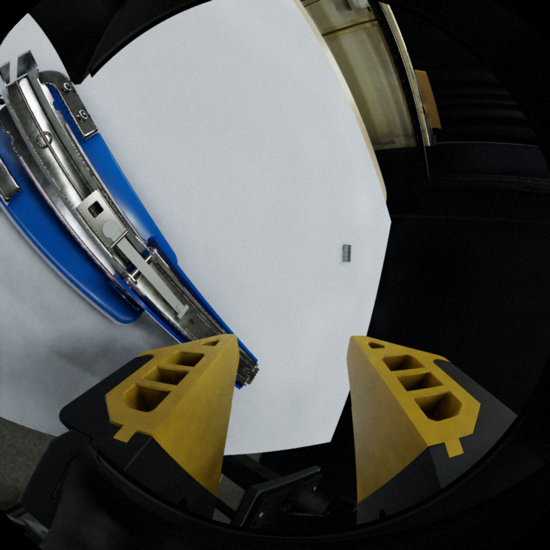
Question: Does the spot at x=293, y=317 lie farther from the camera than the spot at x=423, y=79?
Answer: no

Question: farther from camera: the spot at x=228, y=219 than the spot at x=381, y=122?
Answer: no

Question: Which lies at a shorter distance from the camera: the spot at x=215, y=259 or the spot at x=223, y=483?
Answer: The spot at x=215, y=259 sits closer.

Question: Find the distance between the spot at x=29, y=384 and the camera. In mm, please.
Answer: Roughly 69 millimeters.

